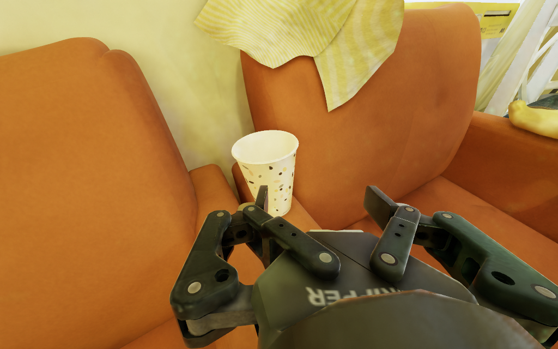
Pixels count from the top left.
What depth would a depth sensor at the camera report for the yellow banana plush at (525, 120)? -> Maybe 41.6 cm.
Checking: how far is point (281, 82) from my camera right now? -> Around 26.8 cm.
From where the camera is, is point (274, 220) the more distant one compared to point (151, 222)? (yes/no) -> No.
